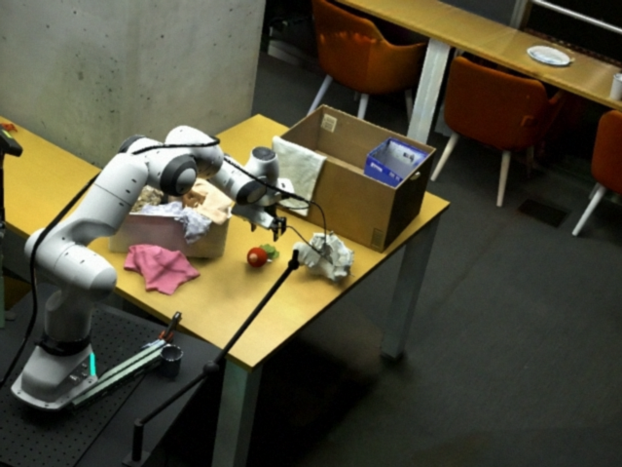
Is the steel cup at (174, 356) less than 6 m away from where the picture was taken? yes
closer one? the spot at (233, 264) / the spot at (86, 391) the spot at (86, 391)
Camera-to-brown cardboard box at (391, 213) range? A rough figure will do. 3.1 m
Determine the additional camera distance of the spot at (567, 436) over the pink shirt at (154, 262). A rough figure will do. 0.8 m
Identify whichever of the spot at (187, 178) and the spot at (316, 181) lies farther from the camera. the spot at (316, 181)
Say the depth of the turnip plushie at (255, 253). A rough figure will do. 3.0 m
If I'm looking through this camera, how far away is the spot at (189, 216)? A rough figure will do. 2.9 m
